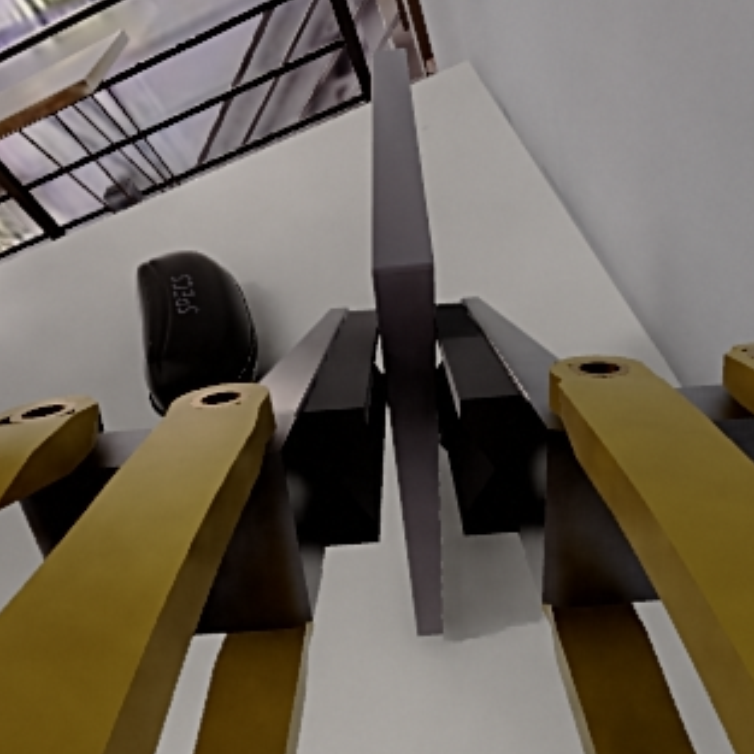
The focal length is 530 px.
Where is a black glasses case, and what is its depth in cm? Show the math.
Position in the image: (196, 324)
Edge pixels: (139, 341), (250, 313)
Size in pixels = √((250 - 139)² + (341 - 313)²) = 114 px
True size ≈ 6.8 cm
Depth = focal length · true size / size in pixels = 530 · 6.8 / 114 = 31.6 cm
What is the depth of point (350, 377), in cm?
7.8
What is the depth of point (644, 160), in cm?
21.0
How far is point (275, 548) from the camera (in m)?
0.057
